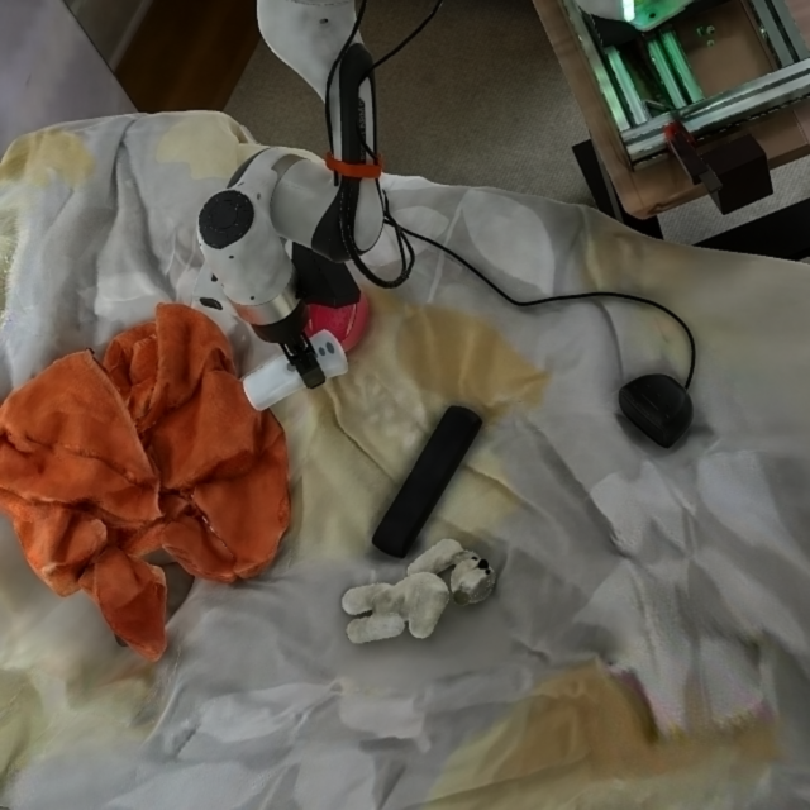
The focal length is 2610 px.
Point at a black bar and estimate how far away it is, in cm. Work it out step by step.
Location: (452, 451)
Edges: (384, 553), (469, 408)
Size in pixels = √((469 - 384)² + (553 - 408)²) = 168 px
Physical size ≈ 21.4 cm
Distance from the camera = focal length · physical size / size in pixels = 2610 · 21.4 / 168 = 332.5 cm
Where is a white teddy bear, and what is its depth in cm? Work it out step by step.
Location: (425, 590)
Edges: (348, 635), (485, 560)
Size in pixels = √((485 - 348)² + (635 - 560)²) = 156 px
Physical size ≈ 19.5 cm
Distance from the camera = focal length · physical size / size in pixels = 2610 · 19.5 / 156 = 326.2 cm
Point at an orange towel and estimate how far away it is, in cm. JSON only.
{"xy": [77, 490], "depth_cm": 332.9}
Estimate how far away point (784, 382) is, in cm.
324.7
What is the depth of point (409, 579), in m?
3.209
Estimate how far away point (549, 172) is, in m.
4.336
